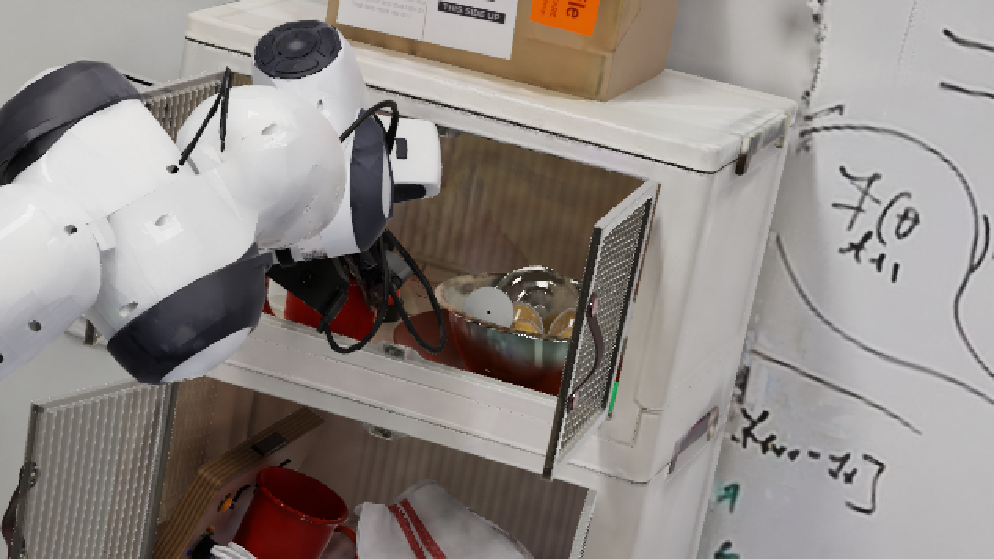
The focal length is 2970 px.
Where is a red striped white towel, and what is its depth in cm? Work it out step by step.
Location: (434, 536)
Endpoints: (356, 543), (522, 543)
Size in pixels = 522 − 356 = 166 px
Actual size ≈ 14.7 cm
Depth = focal length × actual size ÷ size in pixels = 2970 × 14.7 ÷ 166 = 263.0 cm
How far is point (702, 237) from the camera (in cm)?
239.0
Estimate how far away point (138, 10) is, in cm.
293.4
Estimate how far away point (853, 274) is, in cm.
266.2
